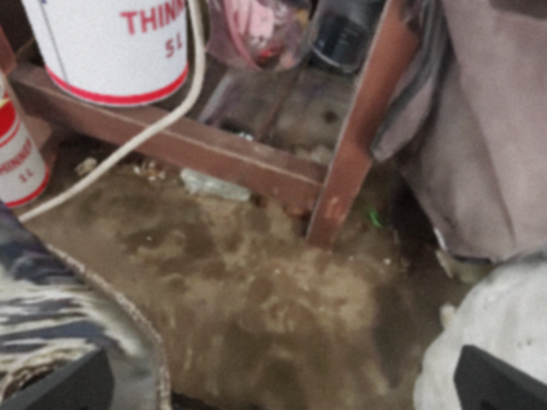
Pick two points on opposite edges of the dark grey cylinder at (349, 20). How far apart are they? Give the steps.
Actual size ≈ 9.5 cm
Endpoints: (315, 12), (373, 26)
Size in the image = √((373 − 315)² + (26 − 12)²) = 60 px
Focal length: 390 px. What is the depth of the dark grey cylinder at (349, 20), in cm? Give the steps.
Distance from the camera = focal length × actual size / size in the image = 390 × 9.5 / 60 = 61.8 cm
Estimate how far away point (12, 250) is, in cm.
29.4
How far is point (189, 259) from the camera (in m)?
0.618
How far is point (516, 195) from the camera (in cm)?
35.6
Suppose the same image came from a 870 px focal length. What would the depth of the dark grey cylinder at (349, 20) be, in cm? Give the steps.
Distance from the camera = focal length × actual size / size in the image = 870 × 9.5 / 60 = 137.8 cm
